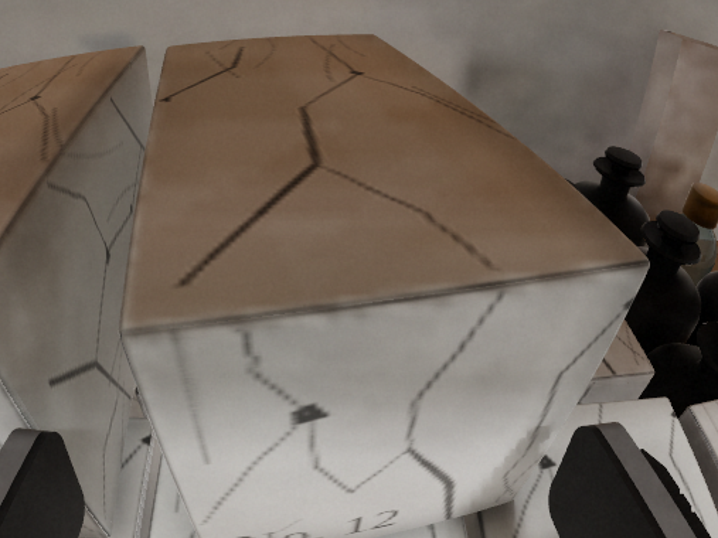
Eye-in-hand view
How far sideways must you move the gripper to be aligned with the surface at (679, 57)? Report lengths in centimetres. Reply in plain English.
The side-to-side move that centers the gripper on the surface at (679, 57) is 30.3 centimetres right.
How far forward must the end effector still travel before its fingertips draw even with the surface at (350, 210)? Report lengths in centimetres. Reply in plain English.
The forward offset of the surface at (350, 210) from the gripper's fingertips along the gripper's pointing direction is 0.9 centimetres.
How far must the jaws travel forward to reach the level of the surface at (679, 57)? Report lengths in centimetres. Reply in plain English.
The gripper's remaining advance to be level with the surface at (679, 57) is 28.5 centimetres.
